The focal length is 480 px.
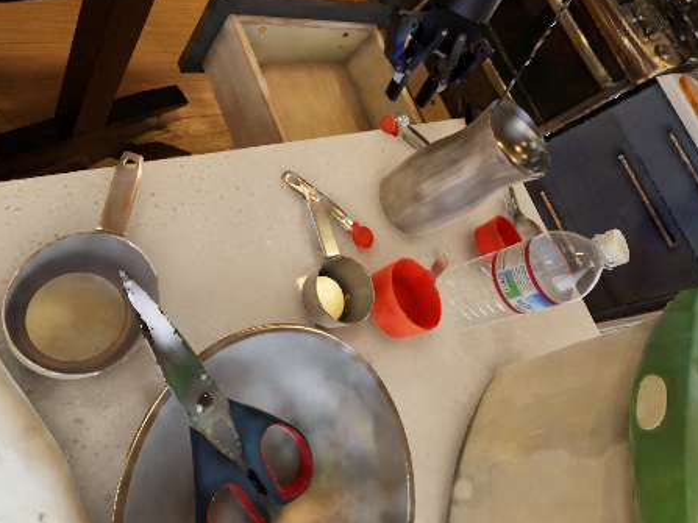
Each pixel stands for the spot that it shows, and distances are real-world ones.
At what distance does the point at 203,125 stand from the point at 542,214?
1.30m

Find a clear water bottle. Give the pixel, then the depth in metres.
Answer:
[519,283], 0.419 metres

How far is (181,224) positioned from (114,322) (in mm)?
91

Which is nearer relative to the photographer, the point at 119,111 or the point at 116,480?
the point at 116,480

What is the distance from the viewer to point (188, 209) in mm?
393

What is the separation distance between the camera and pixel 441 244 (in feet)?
1.84

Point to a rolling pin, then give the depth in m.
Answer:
(47, 503), 0.264 m

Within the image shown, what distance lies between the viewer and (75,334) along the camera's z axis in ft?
1.06

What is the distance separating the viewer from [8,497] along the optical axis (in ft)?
0.84

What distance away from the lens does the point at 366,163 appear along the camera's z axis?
0.53m

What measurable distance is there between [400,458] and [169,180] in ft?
0.91

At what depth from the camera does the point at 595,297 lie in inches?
72.15

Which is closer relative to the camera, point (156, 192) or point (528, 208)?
point (156, 192)

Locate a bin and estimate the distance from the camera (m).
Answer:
(558,478), 0.372 m

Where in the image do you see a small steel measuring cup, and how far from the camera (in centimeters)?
(324, 300), 44.4 centimeters

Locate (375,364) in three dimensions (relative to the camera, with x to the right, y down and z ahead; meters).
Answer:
(0.023, 0.092, 0.458)

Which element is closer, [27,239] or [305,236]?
[27,239]

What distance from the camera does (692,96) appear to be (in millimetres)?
1405

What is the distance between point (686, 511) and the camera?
11.15 inches

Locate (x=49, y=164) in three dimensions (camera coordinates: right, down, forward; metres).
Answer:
(-0.770, -0.253, 1.188)

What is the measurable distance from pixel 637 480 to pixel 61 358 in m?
0.36
